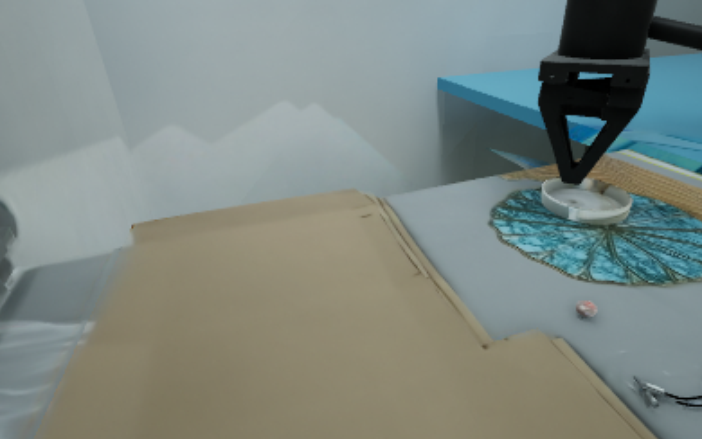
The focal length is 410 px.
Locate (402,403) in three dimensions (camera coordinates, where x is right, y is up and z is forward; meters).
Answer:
(0.023, -0.081, 0.181)

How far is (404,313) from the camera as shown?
9.12 inches

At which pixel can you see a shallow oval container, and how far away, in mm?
(587, 204), 346 mm

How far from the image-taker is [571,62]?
0.868 feet

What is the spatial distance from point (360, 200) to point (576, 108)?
18.6 centimetres

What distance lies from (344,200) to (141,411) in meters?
0.221

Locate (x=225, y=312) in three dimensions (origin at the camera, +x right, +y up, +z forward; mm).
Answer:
(-71, -53, 243)

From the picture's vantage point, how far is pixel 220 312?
24.3 centimetres

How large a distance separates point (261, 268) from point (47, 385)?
121 millimetres

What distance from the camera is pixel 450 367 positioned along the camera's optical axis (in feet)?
0.644

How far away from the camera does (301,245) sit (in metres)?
0.302

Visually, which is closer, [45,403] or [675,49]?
[45,403]

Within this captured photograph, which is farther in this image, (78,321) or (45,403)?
(78,321)

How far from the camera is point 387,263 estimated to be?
0.276 m

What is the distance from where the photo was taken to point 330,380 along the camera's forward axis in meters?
0.195

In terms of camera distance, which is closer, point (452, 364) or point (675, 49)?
point (452, 364)

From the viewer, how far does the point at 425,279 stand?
0.847 ft

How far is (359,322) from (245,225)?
14.6cm

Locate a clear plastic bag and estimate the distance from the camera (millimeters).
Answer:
[0,375], 216 millimeters

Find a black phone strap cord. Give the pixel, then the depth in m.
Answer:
(647, 391), 0.181 m
